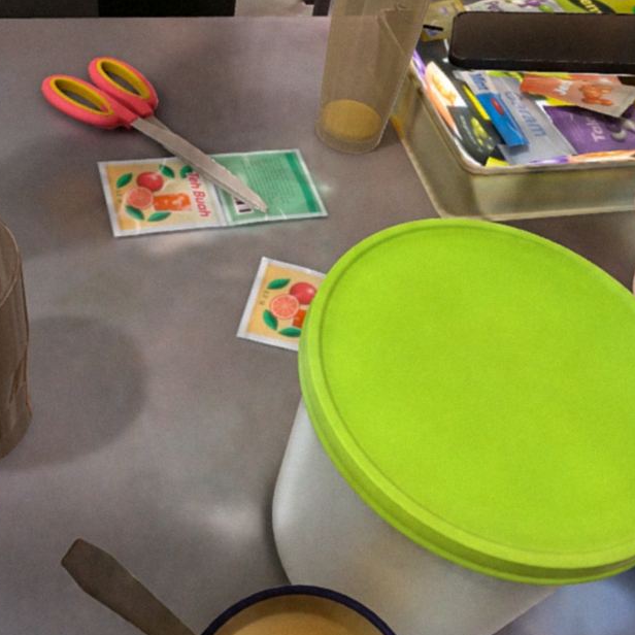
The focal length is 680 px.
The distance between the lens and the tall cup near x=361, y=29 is 44.7 centimetres.
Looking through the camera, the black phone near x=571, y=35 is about 54.1 centimetres away.
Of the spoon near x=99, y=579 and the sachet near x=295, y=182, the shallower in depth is the spoon.
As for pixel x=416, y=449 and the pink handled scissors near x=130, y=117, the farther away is the pink handled scissors near x=130, y=117.
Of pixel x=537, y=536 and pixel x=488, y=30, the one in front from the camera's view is pixel x=537, y=536.
